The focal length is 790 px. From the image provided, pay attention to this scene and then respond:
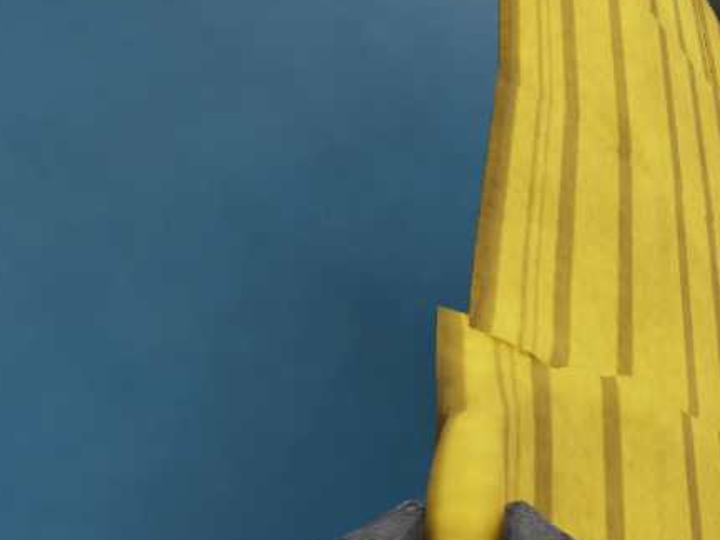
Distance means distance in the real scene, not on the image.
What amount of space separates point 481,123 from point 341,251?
0.207 m

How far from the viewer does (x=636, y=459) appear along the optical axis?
19.6cm

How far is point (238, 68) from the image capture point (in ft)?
1.913

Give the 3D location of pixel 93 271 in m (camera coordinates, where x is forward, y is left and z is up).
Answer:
(0.480, 0.141, 0.002)

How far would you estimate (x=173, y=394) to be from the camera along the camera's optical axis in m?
0.474

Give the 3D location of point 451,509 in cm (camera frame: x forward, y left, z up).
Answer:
(13.0, -1.5, -3.7)

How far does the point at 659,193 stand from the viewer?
244mm

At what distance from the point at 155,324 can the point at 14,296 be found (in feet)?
0.231

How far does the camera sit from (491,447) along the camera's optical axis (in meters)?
0.139

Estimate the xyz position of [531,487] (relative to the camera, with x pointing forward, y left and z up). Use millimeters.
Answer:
(164, -36, -44)

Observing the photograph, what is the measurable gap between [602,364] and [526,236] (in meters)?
0.039

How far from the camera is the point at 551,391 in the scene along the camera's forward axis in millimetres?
182

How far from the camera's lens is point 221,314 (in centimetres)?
50.5

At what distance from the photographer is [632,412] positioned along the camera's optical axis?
20.0cm

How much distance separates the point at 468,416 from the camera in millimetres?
146
